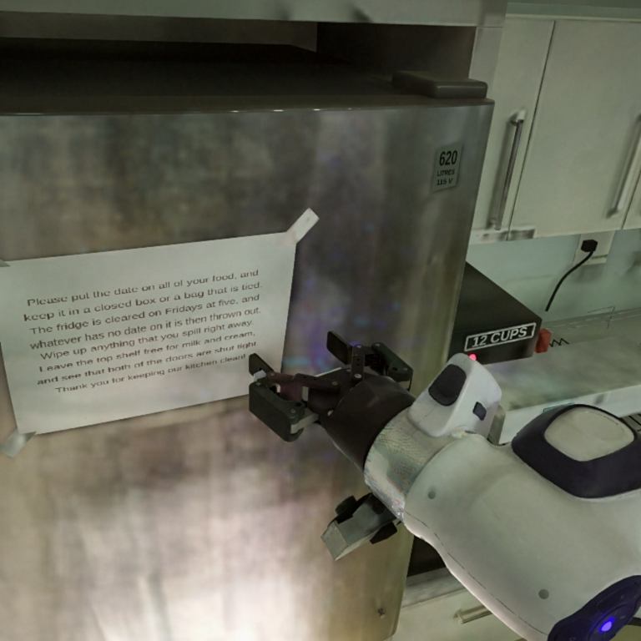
> Which is the closer of the two, the spot at x=189, y=285 or the spot at x=235, y=547?
the spot at x=189, y=285
> Along the viewing direction, how far away is the white paper at pixel x=183, y=327?
586 mm
> Compare the depth of the spot at x=226, y=380 and the spot at x=251, y=70. Which is farther?
the spot at x=251, y=70
> what is distance of the spot at x=122, y=314 to the camera
556 mm
> Estimate the camera's range to the spot at x=285, y=264.
600 mm
> Range to the spot at x=54, y=469?
624 mm
